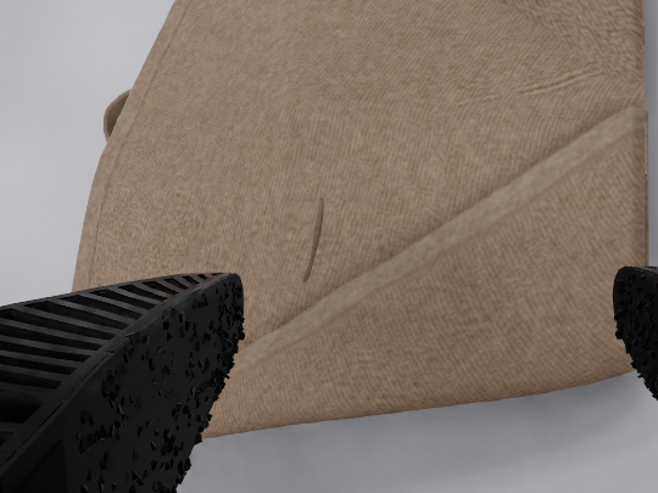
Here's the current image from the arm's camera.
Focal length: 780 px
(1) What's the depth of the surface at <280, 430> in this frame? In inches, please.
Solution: 14.3 inches.
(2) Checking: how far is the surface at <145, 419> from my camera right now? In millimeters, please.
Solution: 87 millimeters.
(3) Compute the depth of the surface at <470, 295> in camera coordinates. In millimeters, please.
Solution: 285 millimeters.
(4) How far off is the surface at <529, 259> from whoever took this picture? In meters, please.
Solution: 0.280 meters.
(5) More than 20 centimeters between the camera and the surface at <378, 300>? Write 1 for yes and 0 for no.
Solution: 1
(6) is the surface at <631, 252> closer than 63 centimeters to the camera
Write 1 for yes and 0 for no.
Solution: 1
